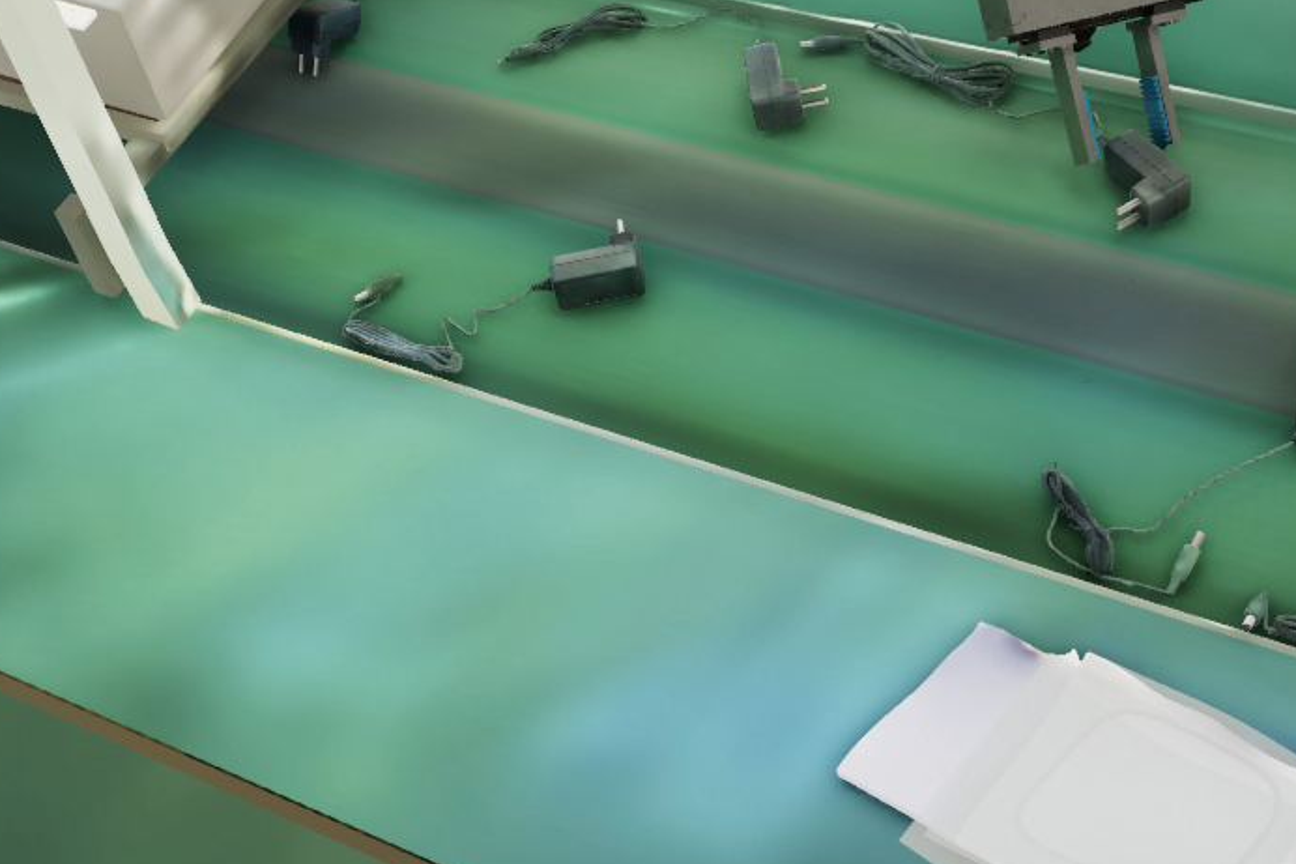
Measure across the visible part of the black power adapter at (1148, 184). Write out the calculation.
Real span ≈ 6.5 cm
Edges: (1139, 133), (1156, 224)
Span in pixels = √((1156 − 1139)² + (224 − 133)²) = 93 px
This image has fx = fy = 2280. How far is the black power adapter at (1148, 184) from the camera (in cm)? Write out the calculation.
Depth = focal length × real span / span in pixels = 2280 × 6.5 / 93 = 159.4 cm
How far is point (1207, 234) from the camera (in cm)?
150.7
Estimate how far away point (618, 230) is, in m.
1.592
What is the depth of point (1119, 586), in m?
1.341
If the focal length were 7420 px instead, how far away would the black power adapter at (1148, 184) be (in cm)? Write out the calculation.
Depth = focal length × real span / span in pixels = 7420 × 6.5 / 93 = 518.6 cm
